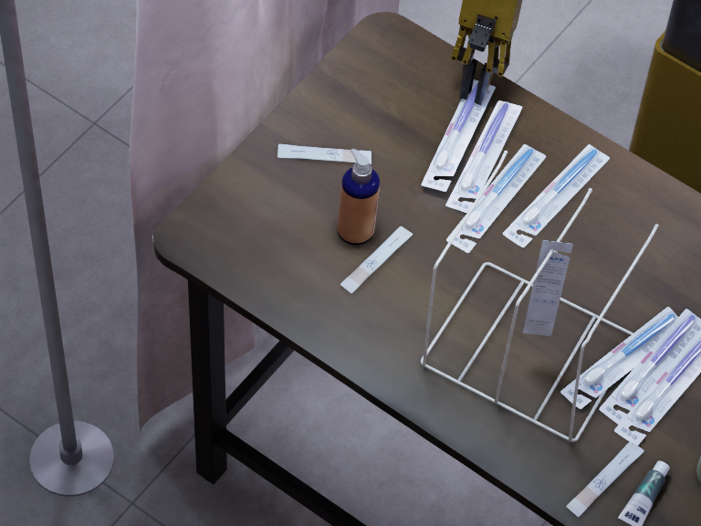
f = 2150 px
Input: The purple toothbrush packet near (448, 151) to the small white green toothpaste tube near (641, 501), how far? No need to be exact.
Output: Looks like 2 feet.
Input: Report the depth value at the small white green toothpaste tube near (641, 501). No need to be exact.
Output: Roughly 10 feet.
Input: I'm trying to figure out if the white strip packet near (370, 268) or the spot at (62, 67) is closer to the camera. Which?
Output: The white strip packet near (370, 268) is closer to the camera.
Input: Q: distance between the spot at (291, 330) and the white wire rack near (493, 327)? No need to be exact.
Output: roughly 1 foot
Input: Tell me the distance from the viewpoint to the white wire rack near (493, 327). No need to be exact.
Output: That's 10 feet.
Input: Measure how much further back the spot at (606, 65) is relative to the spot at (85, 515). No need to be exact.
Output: Something like 2 feet.
